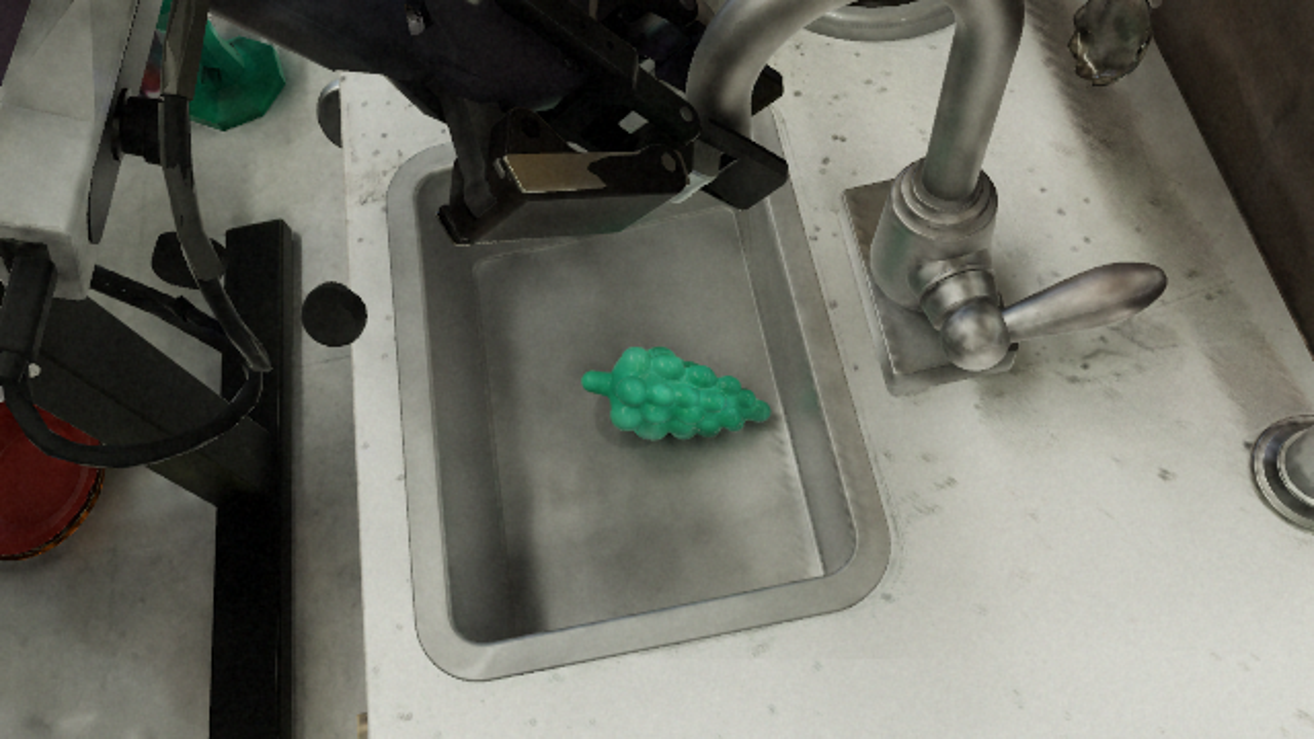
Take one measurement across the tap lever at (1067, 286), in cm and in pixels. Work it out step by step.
Real size ≈ 7.1 cm
Edge pixels: (940, 332), (1138, 262)
Size in the image = √((1138 - 940)² + (332 - 262)²) = 210 px
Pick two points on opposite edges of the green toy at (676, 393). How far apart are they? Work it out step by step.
Real size ≈ 4.0 cm
Edge pixels: (657, 439), (691, 361)
Size in the image = √((691 - 657)² + (439 - 361)²) = 85 px
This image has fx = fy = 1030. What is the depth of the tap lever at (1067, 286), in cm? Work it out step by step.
Depth = focal length × real size / size in the image = 1030 × 7.1 / 210 = 34.8 cm
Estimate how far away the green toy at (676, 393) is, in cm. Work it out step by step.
Depth = focal length × real size / size in the image = 1030 × 4.0 / 85 = 48.5 cm
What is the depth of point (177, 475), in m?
0.933
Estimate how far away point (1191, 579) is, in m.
0.372
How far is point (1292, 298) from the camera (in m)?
0.404
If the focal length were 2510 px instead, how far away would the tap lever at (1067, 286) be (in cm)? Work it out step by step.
Depth = focal length × real size / size in the image = 2510 × 7.1 / 210 = 84.9 cm
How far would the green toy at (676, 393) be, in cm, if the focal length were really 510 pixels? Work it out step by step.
Depth = focal length × real size / size in the image = 510 × 4.0 / 85 = 24.0 cm
